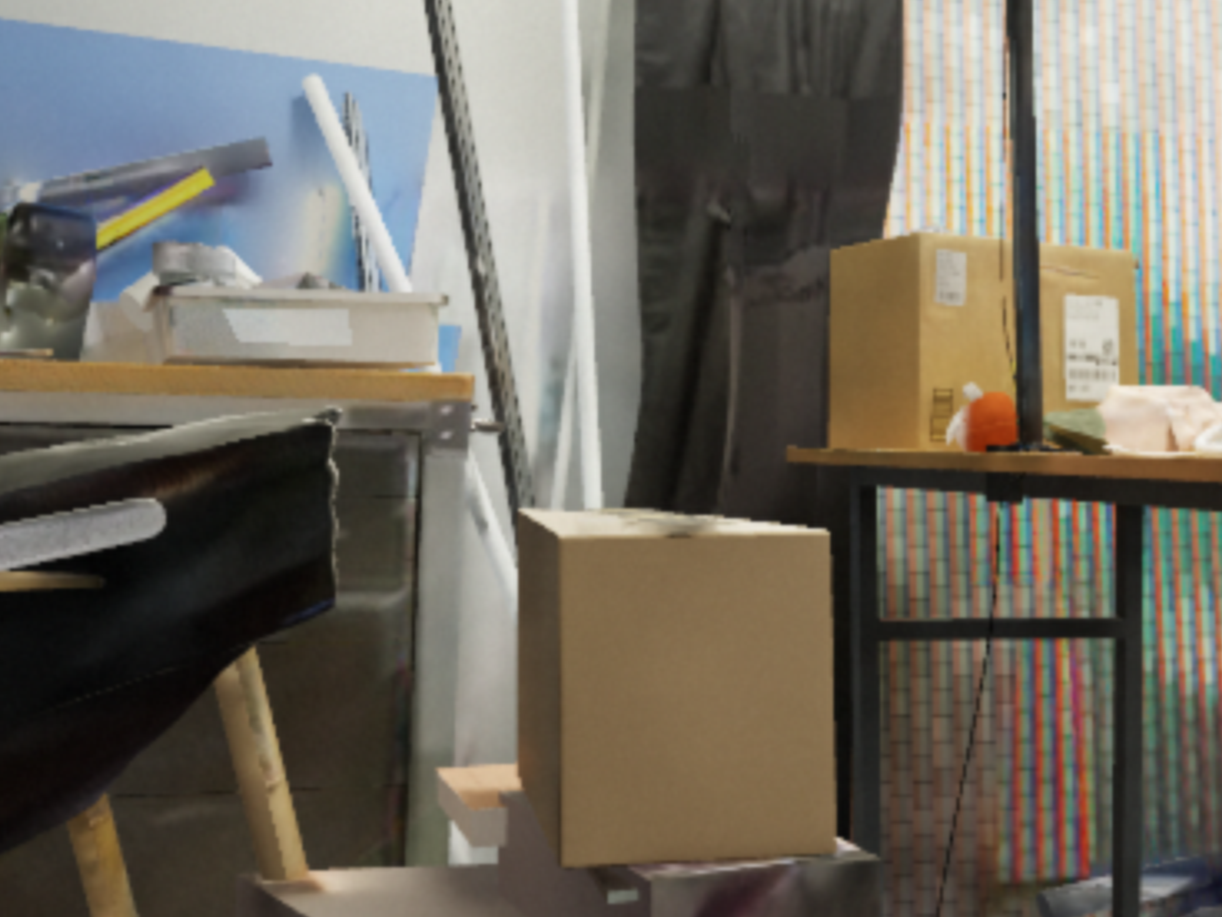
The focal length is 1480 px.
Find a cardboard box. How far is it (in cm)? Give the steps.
Pixel: (682, 725)
Edges: (677, 515), (677, 863)
Apparent span = 863 − 515 = 348 px
Physical span ≈ 27.0 cm
Depth = focal length × physical span ÷ apparent span = 1480 × 27.0 ÷ 348 = 114.8 cm
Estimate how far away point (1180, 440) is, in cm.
197.7
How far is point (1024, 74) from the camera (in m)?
1.757
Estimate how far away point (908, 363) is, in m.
2.137
